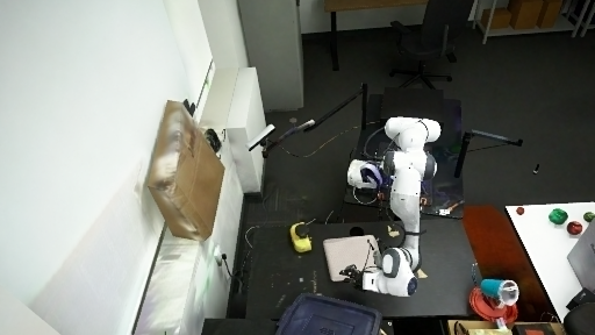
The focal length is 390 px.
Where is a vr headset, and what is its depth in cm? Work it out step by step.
Location: (355, 177)
Edge pixels: (347, 177), (380, 177)
Size in pixels = 380 - 347 = 33 px
Physical size: about 17.7 cm
Distance from the camera = focal length * physical size / size in pixels = 390 * 17.7 / 33 = 209.2 cm
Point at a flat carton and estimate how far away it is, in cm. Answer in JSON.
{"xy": [192, 213], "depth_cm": 189.9}
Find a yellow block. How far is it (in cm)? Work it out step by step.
Location: (300, 247)
Edge pixels: (298, 223), (302, 252)
Size in pixels = sqrt((302 - 298)^2 + (252 - 223)^2) = 29 px
Physical size: about 13.9 cm
Distance from the camera = focal length * physical size / size in pixels = 390 * 13.9 / 29 = 186.9 cm
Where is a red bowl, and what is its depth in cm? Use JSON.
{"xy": [477, 292], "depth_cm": 164.6}
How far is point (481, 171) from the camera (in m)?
3.185
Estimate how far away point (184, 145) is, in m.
1.974
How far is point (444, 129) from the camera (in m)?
2.443
